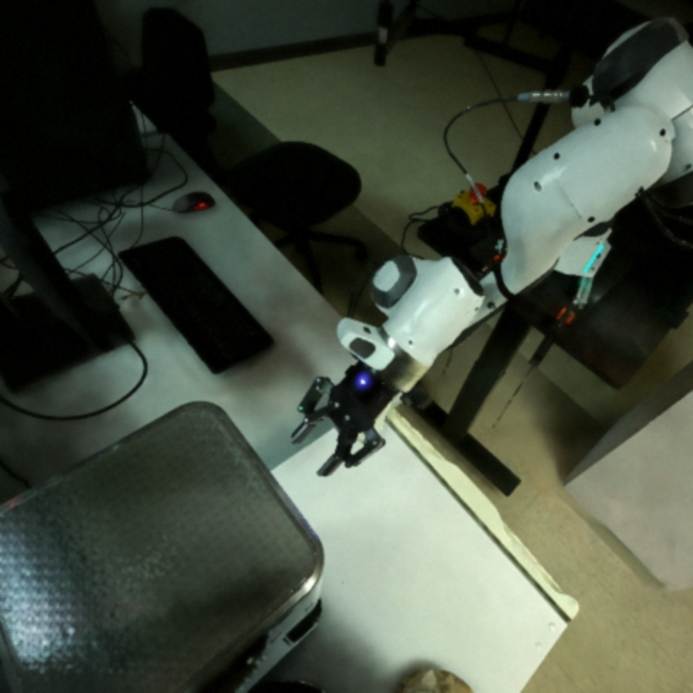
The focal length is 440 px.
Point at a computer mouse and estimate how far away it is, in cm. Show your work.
Location: (197, 198)
Opposite edges: (172, 208), (212, 197)
Apparent size = √((212 − 172)² + (208 − 197)²) = 41 px
True size ≈ 11.3 cm
Depth = focal length × true size ÷ apparent size = 440 × 11.3 ÷ 41 = 121.3 cm
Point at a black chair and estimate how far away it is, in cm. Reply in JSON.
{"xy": [301, 202], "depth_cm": 173.2}
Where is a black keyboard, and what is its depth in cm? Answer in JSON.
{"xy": [225, 338], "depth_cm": 100.8}
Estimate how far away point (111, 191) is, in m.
1.247
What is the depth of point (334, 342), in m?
1.078
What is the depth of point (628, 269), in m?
1.133
